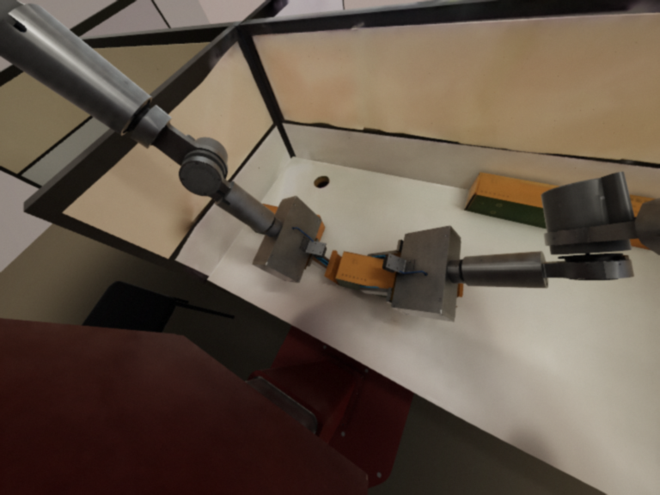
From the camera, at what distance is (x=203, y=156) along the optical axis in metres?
0.280

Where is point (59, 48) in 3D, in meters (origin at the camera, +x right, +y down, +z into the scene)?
(-0.251, -0.185, 0.194)

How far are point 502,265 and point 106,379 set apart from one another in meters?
0.388

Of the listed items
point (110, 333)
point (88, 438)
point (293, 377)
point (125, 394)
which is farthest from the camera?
point (293, 377)

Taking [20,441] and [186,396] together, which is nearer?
[20,441]

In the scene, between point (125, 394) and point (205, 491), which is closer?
point (205, 491)

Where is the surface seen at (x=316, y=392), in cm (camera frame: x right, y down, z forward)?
(-2.4, 26.3, 37.9)

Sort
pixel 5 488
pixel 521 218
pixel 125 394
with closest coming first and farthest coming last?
pixel 5 488 → pixel 125 394 → pixel 521 218

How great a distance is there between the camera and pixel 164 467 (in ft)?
0.337

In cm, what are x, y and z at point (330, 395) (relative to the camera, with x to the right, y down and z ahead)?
(0.1, 28.4, 40.0)

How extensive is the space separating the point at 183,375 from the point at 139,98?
11.79 inches

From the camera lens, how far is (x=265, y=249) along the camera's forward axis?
1.189 feet

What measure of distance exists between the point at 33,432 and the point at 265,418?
14.0cm

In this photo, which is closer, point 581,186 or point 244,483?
point 244,483

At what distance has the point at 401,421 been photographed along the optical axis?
687 millimetres

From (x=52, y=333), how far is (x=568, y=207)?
18.28 inches

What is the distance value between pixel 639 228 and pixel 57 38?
1.715 ft

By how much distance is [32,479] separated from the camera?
75 millimetres

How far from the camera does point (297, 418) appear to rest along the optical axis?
0.274m

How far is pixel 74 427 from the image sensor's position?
10.0cm

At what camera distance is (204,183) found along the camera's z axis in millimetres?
286

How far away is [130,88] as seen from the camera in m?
0.231

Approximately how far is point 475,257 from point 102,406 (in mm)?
382
